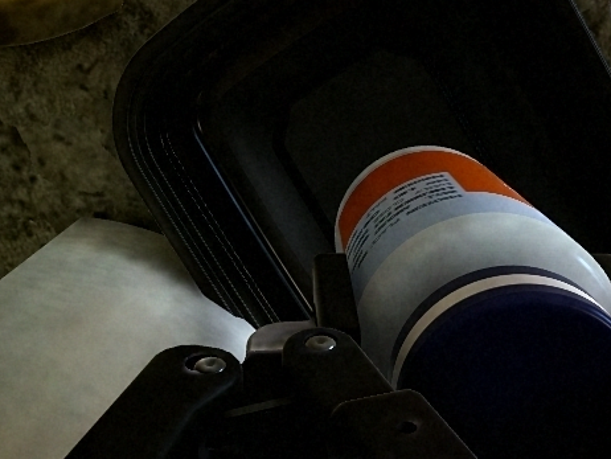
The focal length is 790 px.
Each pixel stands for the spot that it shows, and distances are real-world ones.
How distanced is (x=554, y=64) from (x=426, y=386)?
0.177 metres

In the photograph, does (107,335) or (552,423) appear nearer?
(552,423)

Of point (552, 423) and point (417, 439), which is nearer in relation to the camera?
point (417, 439)

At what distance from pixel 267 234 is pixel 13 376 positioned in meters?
0.142

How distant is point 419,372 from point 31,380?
0.101 m

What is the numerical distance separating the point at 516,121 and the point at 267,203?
0.327 feet

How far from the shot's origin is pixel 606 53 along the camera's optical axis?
0.292 meters

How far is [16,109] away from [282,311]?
0.126m

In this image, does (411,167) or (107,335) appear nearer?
(411,167)

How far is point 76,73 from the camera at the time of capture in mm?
293

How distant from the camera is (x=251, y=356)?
0.426 ft

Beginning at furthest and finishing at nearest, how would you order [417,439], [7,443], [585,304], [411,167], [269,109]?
[269,109] → [411,167] → [7,443] → [585,304] → [417,439]

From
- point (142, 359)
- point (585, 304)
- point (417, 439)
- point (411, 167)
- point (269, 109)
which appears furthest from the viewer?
point (269, 109)

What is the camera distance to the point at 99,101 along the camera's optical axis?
11.66 inches

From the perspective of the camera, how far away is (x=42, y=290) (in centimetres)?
22.8

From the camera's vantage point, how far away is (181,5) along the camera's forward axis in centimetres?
28.7

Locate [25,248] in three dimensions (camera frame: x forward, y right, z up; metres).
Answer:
(0.312, -0.110, -0.007)

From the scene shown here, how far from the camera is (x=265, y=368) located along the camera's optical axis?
12.6cm

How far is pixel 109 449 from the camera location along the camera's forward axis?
0.097 meters

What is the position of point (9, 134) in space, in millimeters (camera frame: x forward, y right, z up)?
(300, -112, 36)

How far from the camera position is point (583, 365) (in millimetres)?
120

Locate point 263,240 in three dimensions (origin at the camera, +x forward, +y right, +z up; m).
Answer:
(0.308, -0.016, -0.004)

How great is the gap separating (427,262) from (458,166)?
2.21 inches
